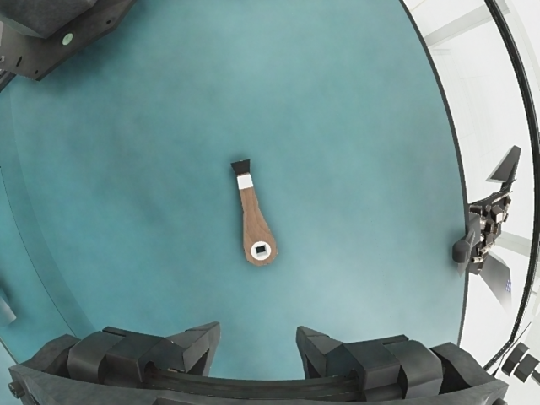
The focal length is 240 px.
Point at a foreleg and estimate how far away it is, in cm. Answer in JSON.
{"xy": [251, 224], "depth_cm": 17.8}
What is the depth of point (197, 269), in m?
0.19
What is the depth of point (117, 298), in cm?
17.9
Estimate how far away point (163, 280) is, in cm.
18.3
